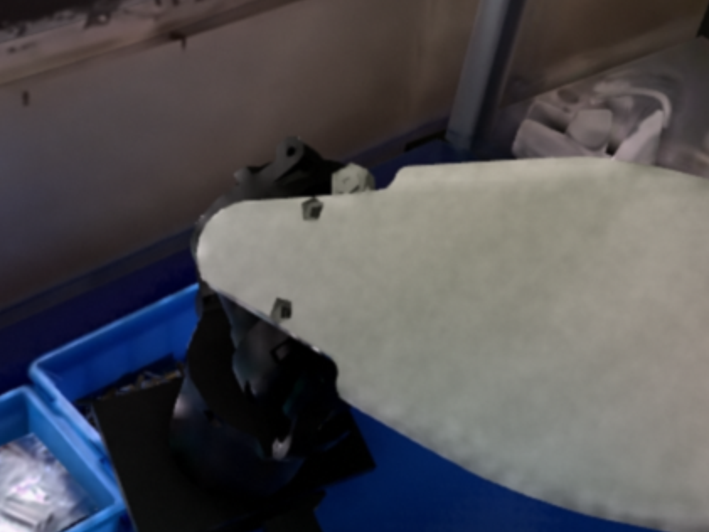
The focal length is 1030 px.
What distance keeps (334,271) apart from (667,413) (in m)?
0.099

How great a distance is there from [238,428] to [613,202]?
0.169m

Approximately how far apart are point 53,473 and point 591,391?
0.357m

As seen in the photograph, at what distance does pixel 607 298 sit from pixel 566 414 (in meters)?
0.031

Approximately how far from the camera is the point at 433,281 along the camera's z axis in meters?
0.274

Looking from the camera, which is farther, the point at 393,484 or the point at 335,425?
the point at 393,484

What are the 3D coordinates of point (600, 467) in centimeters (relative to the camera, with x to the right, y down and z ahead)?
(5.9, 4.9, 24.5)

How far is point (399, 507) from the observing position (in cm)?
58.7

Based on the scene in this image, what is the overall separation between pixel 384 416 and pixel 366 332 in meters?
0.023

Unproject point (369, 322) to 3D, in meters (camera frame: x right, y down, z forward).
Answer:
(0.004, 0.015, 0.279)

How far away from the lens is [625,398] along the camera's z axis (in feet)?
0.807

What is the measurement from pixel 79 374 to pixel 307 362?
0.304m

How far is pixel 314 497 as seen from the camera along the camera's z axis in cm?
45.2

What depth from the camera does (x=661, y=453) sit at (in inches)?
9.46

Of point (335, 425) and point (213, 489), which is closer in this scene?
point (335, 425)

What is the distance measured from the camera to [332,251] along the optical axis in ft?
0.949

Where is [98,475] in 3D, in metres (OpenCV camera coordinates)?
(-0.123, 0.101, 0.514)

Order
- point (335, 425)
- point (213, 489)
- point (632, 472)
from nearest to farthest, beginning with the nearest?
point (632, 472), point (335, 425), point (213, 489)

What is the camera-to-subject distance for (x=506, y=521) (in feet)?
1.934

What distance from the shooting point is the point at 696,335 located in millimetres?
243

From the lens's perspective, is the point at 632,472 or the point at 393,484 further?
the point at 393,484

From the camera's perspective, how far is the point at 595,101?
102.3 cm

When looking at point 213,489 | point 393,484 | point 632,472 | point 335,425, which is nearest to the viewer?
point 632,472
